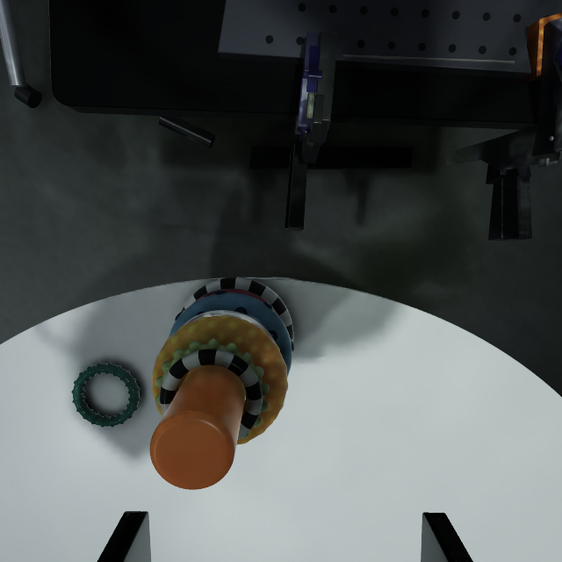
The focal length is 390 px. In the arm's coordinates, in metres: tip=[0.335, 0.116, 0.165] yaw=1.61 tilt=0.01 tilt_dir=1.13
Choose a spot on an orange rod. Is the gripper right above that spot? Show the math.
Orange rod: pixel (190, 435)
Spot straight below the gripper: (282, 383)
Error right in the image ≈ -0.042 m
Error up in the image ≈ 0.006 m, ignoring height (the point only appears below the landing spot because of the viewpoint)
Image right, in the arm's axes = (cos(yaw), sin(yaw)) = (cos(1.61), sin(1.61)) = (-0.039, 0.999)
Image up, in the arm's axes = (-sin(yaw), cos(yaw)) = (-0.999, -0.039)
Move = error right × image right + error up × image up = -0.042 × (-0.039, 0.999) + 0.006 × (-0.999, -0.039) = (-0.004, -0.042) m
New position = tip + move = (0.335, 0.116) + (-0.004, -0.042) = (0.331, 0.074) m
Length of the move = √((-0.004)² + (-0.042)²) = 0.042 m
Lined up (within 0.02 m)? 0.042 ≥ 0.02, so no
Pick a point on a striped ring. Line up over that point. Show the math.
Striped ring: pixel (233, 364)
Spot straight below the gripper: (282, 383)
Error right in the image ≈ -0.028 m
Error up in the image ≈ 0.021 m
Image right, in the arm's axes = (cos(yaw), sin(yaw)) = (cos(1.61), sin(1.61)) = (-0.039, 0.999)
Image up, in the arm's axes = (-sin(yaw), cos(yaw)) = (-0.999, -0.039)
Move = error right × image right + error up × image up = -0.028 × (-0.039, 0.999) + 0.021 × (-0.999, -0.039) = (-0.020, -0.029) m
New position = tip + move = (0.335, 0.116) + (-0.020, -0.029) = (0.315, 0.087) m
Length of the move = √((-0.020)² + (-0.029)²) = 0.035 m
Lined up before moving (within 0.02 m)? 0.035 ≥ 0.02, so no
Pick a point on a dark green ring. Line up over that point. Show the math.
Dark green ring: pixel (98, 421)
Spot straight below the gripper: (282, 383)
Error right in the image ≈ -0.170 m
Error up in the image ≈ -0.083 m
Image right, in the arm's axes = (cos(yaw), sin(yaw)) = (cos(1.61), sin(1.61)) = (-0.039, 0.999)
Image up, in the arm's axes = (-sin(yaw), cos(yaw)) = (-0.999, -0.039)
Move = error right × image right + error up × image up = -0.170 × (-0.039, 0.999) + (-0.083) × (-0.999, -0.039) = (0.090, -0.167) m
New position = tip + move = (0.335, 0.116) + (0.090, -0.167) = (0.425, -0.051) m
Length of the move = √(0.090² + (-0.167)²) = 0.190 m
Lined up before moving (within 0.02 m)? 0.190 ≥ 0.02, so no
